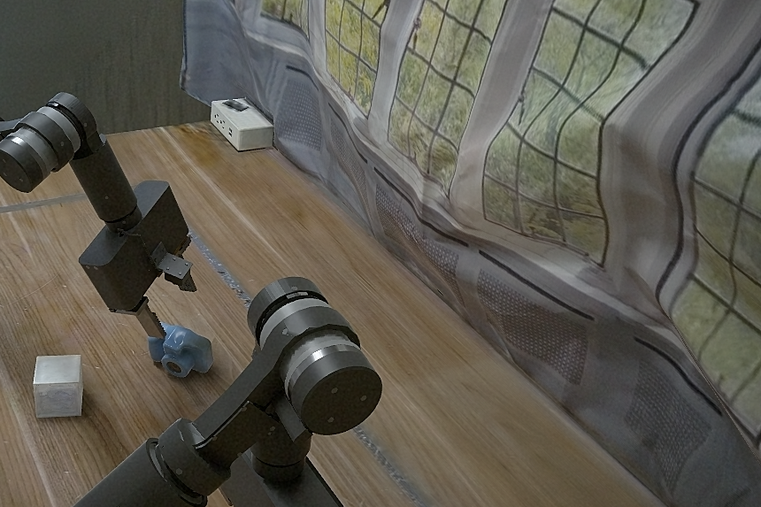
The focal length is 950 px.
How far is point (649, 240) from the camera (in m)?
1.000
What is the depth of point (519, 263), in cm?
119.3
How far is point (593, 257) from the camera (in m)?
1.092
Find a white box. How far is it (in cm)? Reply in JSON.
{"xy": [249, 123], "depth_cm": 177.5}
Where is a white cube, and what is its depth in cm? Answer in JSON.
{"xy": [52, 390], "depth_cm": 111.2}
